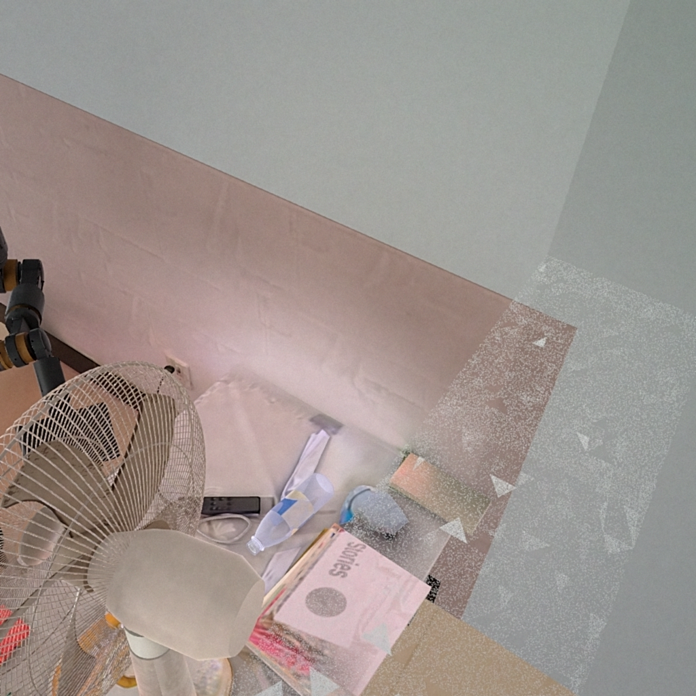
Which is further off, the table fan at [159, 601] or the black remote control at [240, 502]? Answer in a sentence. Answer: Between the black remote control at [240, 502] and the table fan at [159, 601], the one that lies farther from the camera is the black remote control.
Give the 3D distance separating the spot at pixel [175, 542] and the black remote control at [240, 502]. Give it in centimetres. Answer in a sentence. Answer: The vector from the spot at pixel [175, 542] to the black remote control at [240, 502] has a length of 54.0 centimeters.
I'd like to know how much farther the spot at pixel [25, 336] is than the spot at pixel [230, 635] from where the camera is. Give it in centimetres. Answer in a sentence. Answer: Along the optical axis, the spot at pixel [25, 336] is offset behind the spot at pixel [230, 635] by 38.7 centimeters.
For this image, determine the depth of the spot at pixel [167, 667]. Give it in centimetres. Answer in a sentence. Answer: The spot at pixel [167, 667] lies at roughly 86.7 centimeters from the camera.
Any idea how far the spot at pixel [20, 328] is from the table fan at [159, 601] (centimetres)? Answer in a sentence. Answer: The vector from the spot at pixel [20, 328] to the table fan at [159, 601] has a length of 62.9 centimeters.
How far is the spot at pixel [175, 542] from me, looking through this camera (centimetres)? Answer in a sentence. Answer: The camera's distance to the spot at pixel [175, 542] comes out to 81.2 centimeters.
Between the spot at pixel [230, 635] and the spot at pixel [25, 336], how far is it (centimetres)? Answer in a sentence. Answer: As the crow flies, the spot at pixel [25, 336] to the spot at pixel [230, 635] is 65.6 centimeters.
What's the depth of the spot at pixel [20, 328] in this frame (centimetres)? Answer in a sentence. Answer: The camera sees the spot at pixel [20, 328] at a depth of 118.3 centimeters.
